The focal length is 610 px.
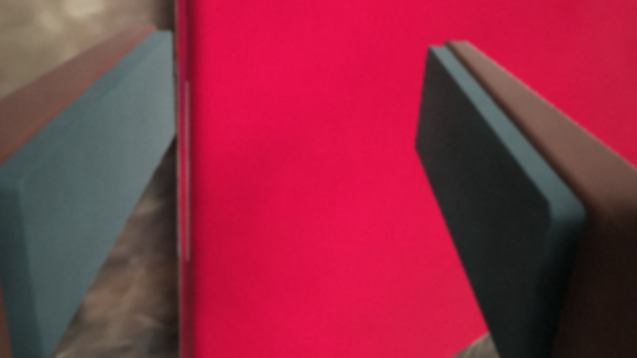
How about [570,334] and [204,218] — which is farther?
[204,218]

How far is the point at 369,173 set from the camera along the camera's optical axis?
0.653 ft

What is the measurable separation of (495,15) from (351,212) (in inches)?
3.21

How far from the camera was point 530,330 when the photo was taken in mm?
57

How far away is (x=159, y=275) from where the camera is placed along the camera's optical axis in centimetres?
19.1

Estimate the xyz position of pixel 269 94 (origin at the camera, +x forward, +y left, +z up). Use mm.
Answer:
(155, 13, 22)

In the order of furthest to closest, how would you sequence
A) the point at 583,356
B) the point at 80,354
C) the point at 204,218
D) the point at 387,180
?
the point at 387,180 > the point at 80,354 > the point at 204,218 > the point at 583,356

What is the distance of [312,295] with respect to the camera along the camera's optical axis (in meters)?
0.212

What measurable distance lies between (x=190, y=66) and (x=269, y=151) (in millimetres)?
35

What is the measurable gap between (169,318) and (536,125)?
0.163 metres

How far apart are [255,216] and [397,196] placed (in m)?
0.062

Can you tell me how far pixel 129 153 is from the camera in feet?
0.267

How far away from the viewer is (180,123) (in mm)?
152

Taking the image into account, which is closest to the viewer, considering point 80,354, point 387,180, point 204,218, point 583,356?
point 583,356

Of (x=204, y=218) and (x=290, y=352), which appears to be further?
(x=290, y=352)

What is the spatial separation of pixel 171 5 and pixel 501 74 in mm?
93

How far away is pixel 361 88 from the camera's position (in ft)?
0.578

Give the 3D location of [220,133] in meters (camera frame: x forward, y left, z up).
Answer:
(0.151, 0.024, 0.012)

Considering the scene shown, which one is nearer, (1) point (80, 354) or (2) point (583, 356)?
(2) point (583, 356)

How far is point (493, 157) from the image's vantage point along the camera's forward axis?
67 mm

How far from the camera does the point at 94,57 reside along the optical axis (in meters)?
0.081

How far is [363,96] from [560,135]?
11.6 centimetres

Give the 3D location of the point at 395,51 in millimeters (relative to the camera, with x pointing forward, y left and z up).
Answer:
(178, -23, 38)
